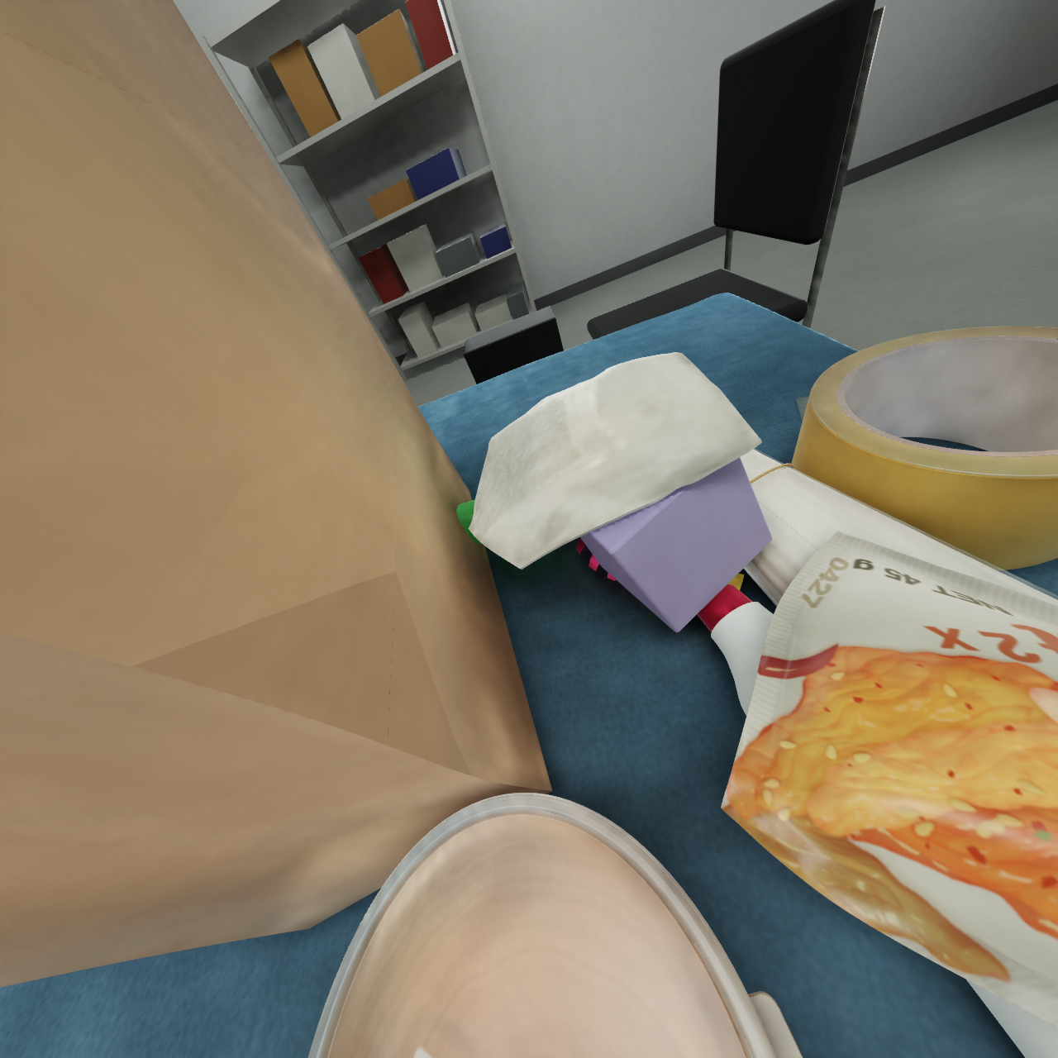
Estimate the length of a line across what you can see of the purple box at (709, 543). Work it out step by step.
True span ~ 5.4 cm
Edges: (624, 586), (764, 516)
Apparent span = sqrt((764 - 624)**2 + (586 - 516)**2) = 157 px
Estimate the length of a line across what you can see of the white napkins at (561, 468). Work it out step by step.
True span ~ 11.4 cm
Edges: (473, 513), (720, 389)
Apparent span = sqrt((720 - 473)**2 + (513 - 389)**2) = 276 px
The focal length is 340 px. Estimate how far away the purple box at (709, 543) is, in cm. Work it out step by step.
Depth = focal length * true span / apparent span = 340 * 5.4 / 157 = 11.7 cm
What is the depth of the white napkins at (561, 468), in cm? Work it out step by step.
Depth = focal length * true span / apparent span = 340 * 11.4 / 276 = 14.0 cm
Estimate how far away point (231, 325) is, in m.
0.065
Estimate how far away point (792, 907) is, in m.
0.095
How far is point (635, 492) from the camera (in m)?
0.108
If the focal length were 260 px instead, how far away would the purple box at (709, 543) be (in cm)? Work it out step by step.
Depth = focal length * true span / apparent span = 260 * 5.4 / 157 = 8.9 cm
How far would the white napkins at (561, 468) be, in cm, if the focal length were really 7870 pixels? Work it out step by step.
Depth = focal length * true span / apparent span = 7870 * 11.4 / 276 = 325.1 cm
